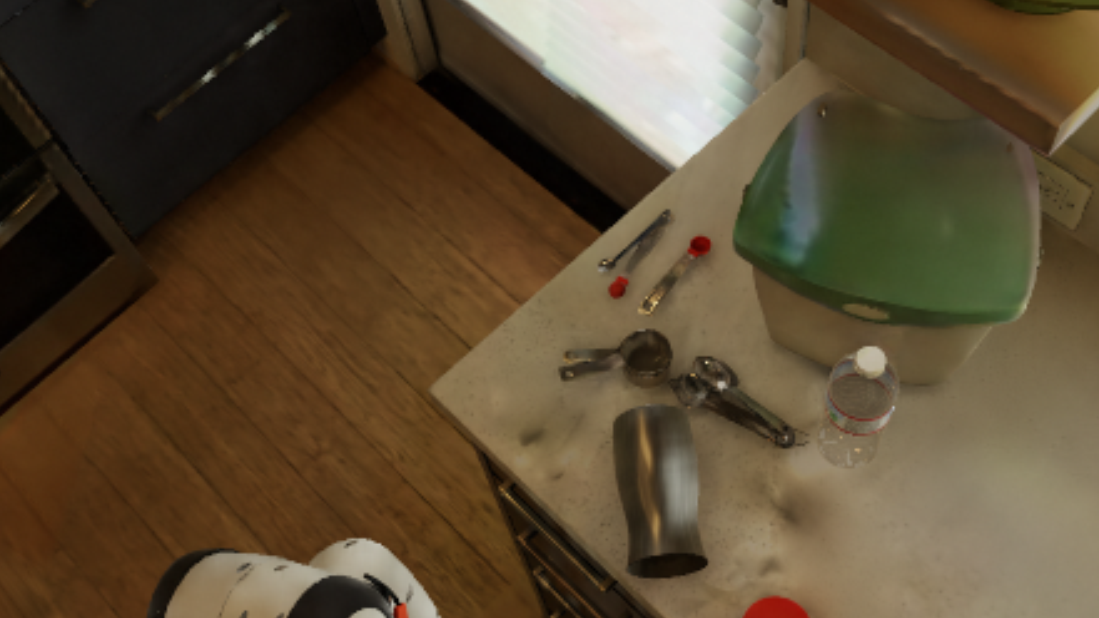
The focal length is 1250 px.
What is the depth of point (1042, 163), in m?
1.335
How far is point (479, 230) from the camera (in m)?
2.586
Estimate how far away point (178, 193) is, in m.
2.552
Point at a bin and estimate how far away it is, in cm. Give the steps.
Pixel: (836, 250)
Edge pixels: (740, 205), (1036, 271)
Apparent span = √((1036 − 740)² + (271 − 205)²) = 303 px
Real span ≈ 27.3 cm
Depth = focal length × real span ÷ apparent span = 1250 × 27.3 ÷ 303 = 112.6 cm
